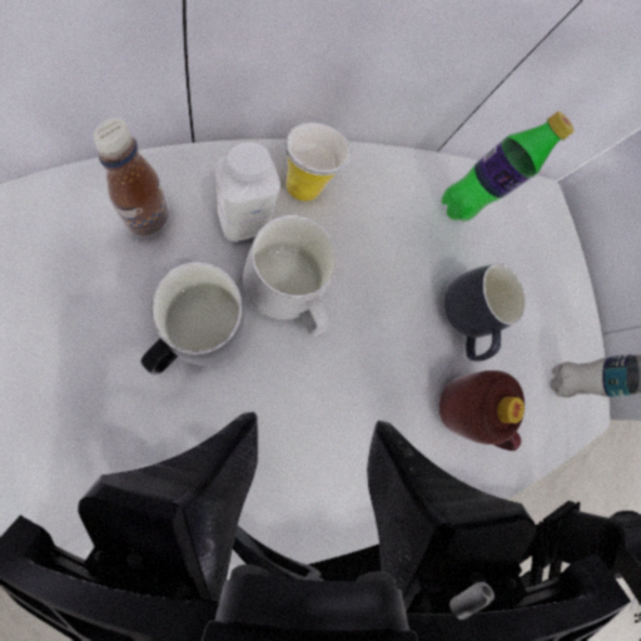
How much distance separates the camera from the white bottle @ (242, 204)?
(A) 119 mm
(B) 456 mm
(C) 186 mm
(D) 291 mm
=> D
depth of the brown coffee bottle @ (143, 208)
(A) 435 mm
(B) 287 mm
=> B
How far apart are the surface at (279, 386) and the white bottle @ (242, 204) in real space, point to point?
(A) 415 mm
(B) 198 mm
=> B
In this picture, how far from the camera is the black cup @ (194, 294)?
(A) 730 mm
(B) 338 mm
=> B
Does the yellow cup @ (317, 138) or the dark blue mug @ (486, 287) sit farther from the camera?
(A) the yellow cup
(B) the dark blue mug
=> B
